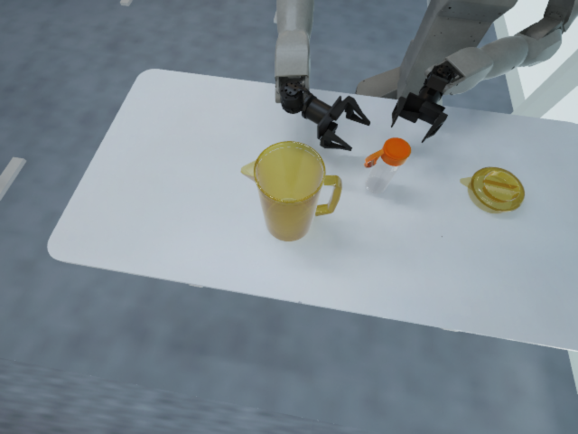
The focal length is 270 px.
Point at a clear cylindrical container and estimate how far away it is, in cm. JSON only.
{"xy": [378, 183], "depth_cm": 78.5}
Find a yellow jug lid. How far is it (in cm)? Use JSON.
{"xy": [499, 193], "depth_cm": 81.3}
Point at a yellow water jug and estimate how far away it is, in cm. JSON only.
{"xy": [294, 183], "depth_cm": 75.7}
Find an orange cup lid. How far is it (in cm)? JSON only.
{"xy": [392, 147], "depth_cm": 68.8}
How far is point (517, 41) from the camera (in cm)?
82.6
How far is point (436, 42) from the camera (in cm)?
98.7
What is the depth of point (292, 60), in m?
0.723
